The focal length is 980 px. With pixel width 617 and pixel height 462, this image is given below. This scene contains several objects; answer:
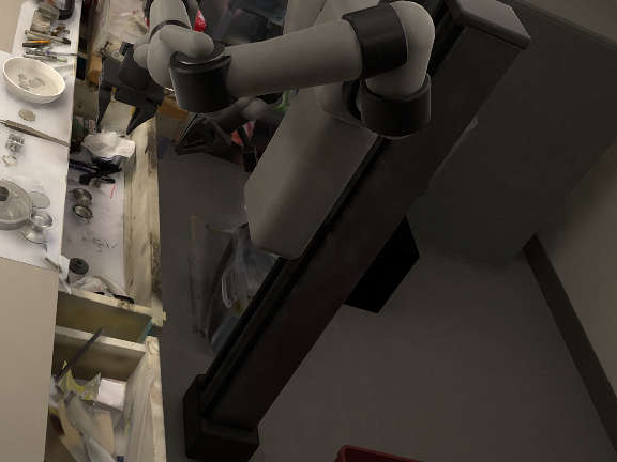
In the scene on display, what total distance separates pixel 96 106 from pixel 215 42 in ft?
2.320

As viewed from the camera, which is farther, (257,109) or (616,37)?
(616,37)

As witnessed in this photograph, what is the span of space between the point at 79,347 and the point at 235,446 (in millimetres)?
614

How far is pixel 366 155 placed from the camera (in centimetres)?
152.9

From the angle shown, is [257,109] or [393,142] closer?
[393,142]

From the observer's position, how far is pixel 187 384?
2075 mm

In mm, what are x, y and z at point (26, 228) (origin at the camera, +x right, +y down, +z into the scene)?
(-394, -4, 1362)

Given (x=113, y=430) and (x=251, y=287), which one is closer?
(x=113, y=430)

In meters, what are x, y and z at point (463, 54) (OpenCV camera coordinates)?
(0.226, -0.259, 1.445)

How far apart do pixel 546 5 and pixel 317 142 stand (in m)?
1.661

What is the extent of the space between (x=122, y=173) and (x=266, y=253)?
0.597 metres

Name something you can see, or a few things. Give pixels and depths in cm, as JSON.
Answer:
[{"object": "silver tweezers", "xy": [12, 124], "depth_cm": 151.5}, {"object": "white cloth", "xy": [119, 154], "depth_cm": 185.2}, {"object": "white dish", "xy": [43, 85], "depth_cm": 163.5}]

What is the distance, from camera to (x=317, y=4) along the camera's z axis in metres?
1.744

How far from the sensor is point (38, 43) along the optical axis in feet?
5.663

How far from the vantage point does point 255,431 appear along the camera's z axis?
194.5 cm

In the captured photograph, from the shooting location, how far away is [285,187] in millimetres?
1529

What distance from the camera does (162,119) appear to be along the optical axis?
2060mm

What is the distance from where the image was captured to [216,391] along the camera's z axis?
1.864m
